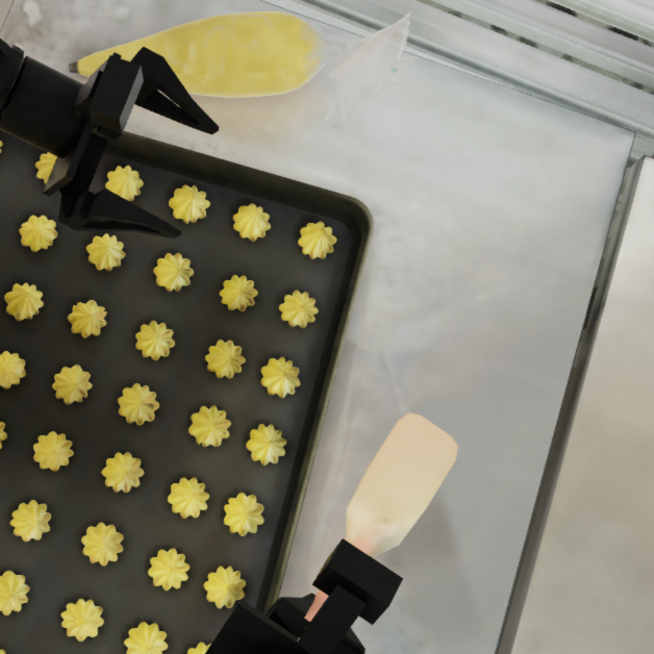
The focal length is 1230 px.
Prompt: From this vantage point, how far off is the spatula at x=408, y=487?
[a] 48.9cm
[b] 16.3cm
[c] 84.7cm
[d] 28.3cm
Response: [c]

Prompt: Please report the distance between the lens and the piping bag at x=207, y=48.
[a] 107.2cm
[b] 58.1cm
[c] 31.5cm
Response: [a]

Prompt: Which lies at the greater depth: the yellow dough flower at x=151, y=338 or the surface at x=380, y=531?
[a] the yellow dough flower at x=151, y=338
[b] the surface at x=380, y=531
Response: [a]

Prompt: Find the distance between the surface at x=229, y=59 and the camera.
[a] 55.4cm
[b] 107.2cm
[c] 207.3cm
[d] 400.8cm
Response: [b]

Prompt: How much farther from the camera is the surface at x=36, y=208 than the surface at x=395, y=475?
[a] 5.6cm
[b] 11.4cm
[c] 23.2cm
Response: [c]

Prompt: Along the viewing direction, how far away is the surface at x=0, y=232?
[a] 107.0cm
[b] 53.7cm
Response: [a]

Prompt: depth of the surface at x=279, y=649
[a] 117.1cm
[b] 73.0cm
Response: [b]

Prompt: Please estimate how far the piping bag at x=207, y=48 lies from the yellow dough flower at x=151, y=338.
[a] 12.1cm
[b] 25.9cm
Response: [b]

